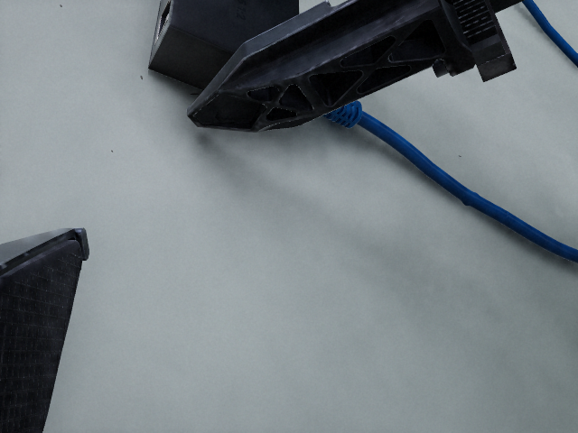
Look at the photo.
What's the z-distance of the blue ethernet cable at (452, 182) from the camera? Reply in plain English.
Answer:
I'd say 24.3 centimeters.
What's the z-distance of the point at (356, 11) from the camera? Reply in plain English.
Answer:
I'd say 15.8 centimeters.
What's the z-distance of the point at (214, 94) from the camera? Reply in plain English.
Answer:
I'd say 17.7 centimeters.
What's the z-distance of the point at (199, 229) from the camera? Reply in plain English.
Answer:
I'd say 17.6 centimeters.
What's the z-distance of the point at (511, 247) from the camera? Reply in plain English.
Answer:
I'd say 24.8 centimeters.
